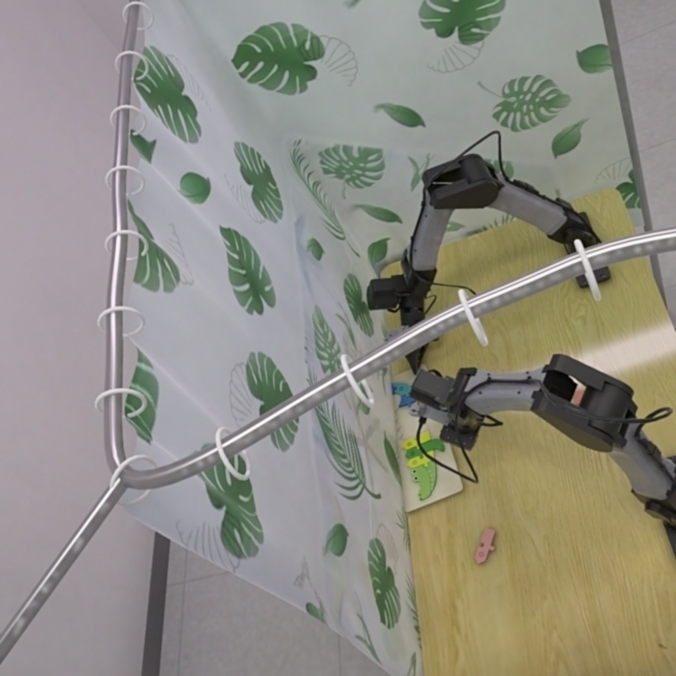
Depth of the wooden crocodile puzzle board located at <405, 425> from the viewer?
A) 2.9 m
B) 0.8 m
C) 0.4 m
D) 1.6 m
D)
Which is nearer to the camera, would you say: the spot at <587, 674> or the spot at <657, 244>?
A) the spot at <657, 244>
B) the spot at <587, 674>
A)
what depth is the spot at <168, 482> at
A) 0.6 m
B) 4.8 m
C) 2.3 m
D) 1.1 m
A)
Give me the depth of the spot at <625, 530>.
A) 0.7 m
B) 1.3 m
B)
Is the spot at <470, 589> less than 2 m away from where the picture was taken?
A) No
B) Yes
B)
